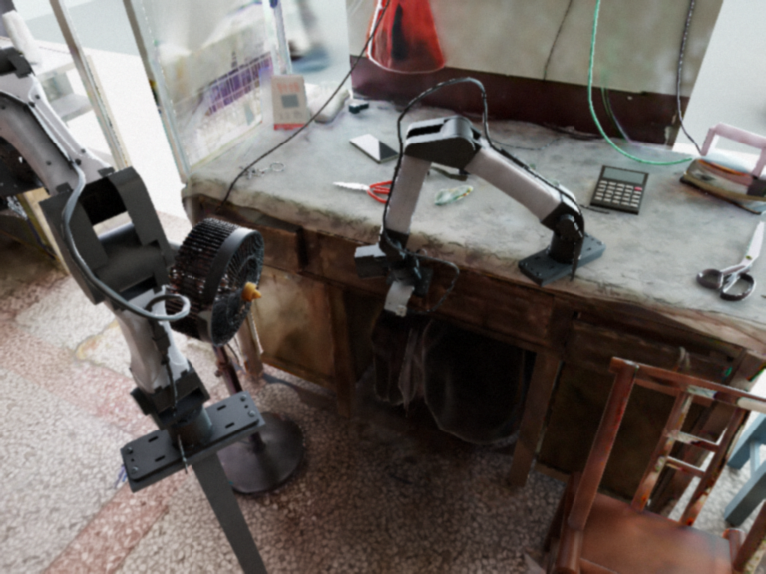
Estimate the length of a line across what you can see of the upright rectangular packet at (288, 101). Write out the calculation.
Real size ≈ 11.0 cm
Opposite edges: (272, 102), (307, 100)
Size in pixels = sqrt((307 - 272)^2 + (102 - 100)^2) = 35 px
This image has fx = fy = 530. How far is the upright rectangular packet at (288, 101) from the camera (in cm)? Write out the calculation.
Distance = focal length * real size / size in pixels = 530 * 11.0 / 35 = 166.6 cm
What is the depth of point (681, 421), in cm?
109.2
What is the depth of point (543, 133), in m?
1.631
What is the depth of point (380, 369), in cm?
179.4
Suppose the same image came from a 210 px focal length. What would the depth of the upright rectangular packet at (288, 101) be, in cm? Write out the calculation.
Distance = focal length * real size / size in pixels = 210 * 11.0 / 35 = 66.0 cm
